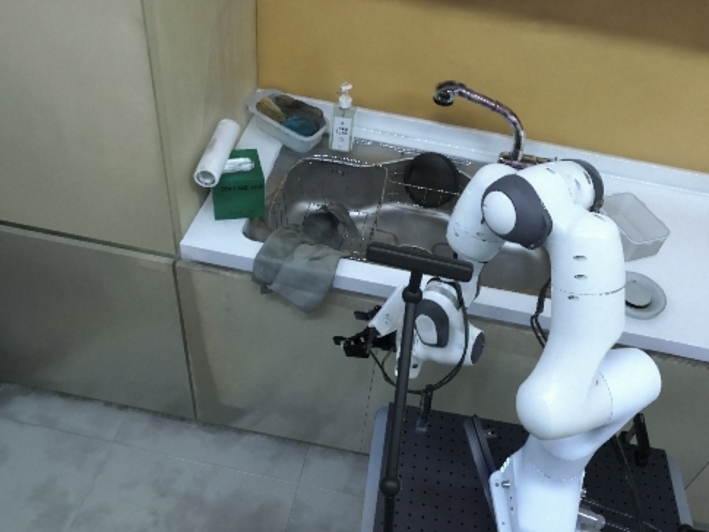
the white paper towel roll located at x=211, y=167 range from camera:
1.52 metres
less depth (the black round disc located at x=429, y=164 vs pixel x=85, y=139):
pixel x=85, y=139
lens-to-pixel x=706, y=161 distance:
1.86 metres
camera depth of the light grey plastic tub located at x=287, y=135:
1.87 metres
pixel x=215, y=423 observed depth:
2.16 metres
